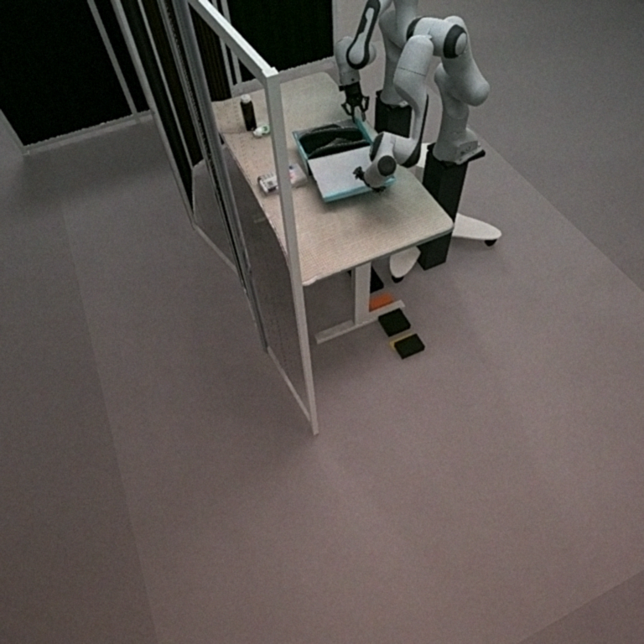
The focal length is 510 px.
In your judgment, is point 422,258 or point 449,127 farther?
point 422,258

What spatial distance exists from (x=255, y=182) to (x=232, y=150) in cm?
26.7

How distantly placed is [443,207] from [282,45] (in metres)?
2.217

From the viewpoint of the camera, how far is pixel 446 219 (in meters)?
2.103

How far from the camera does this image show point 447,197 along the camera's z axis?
8.048ft

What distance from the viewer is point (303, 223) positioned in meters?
2.131

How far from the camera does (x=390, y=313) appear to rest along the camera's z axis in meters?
2.676

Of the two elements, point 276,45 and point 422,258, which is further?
point 276,45

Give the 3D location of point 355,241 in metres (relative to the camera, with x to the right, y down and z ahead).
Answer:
(0.135, -0.326, 2.057)

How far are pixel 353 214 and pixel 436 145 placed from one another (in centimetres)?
52.9

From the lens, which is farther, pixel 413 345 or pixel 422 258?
pixel 422 258

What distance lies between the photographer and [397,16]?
2.212 m

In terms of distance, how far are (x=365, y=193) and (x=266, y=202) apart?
1.427ft

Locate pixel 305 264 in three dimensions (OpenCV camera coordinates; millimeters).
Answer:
(-65, -227, 2003)

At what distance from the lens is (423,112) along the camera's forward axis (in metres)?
1.793

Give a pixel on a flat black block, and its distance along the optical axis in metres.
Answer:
[389,319], 2.653 metres

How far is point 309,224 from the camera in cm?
212.6

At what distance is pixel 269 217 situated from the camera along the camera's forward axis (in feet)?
7.088
